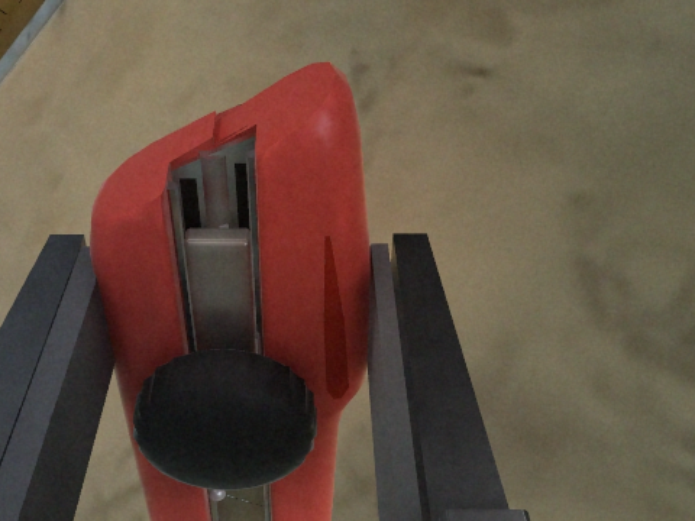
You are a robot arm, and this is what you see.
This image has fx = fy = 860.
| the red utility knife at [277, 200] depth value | 8.6 cm |
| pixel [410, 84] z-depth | 41.3 cm |
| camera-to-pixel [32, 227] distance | 51.3 cm |
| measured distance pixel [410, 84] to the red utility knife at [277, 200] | 33.9 cm |
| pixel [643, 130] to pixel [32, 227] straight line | 35.3 cm |
